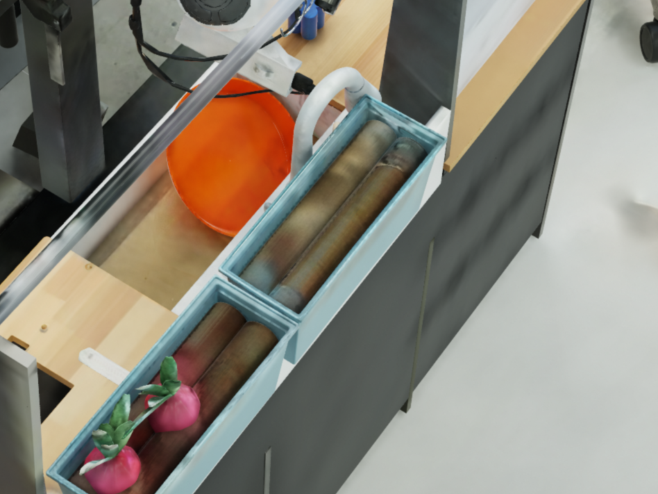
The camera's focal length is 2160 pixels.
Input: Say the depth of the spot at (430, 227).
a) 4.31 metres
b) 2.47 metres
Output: b)
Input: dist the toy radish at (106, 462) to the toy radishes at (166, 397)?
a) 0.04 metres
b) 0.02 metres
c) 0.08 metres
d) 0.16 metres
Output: c)
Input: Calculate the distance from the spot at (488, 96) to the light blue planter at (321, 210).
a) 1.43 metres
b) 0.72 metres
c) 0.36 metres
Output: c)
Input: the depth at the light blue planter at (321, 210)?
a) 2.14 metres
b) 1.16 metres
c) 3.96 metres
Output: a)
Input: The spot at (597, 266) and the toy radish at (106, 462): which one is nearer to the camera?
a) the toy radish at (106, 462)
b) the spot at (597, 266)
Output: a)
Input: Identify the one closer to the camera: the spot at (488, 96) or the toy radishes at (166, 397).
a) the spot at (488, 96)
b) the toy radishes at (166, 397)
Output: b)
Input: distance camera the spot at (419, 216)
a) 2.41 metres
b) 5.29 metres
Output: a)
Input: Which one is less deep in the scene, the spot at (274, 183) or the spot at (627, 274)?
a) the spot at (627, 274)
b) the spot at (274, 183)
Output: b)
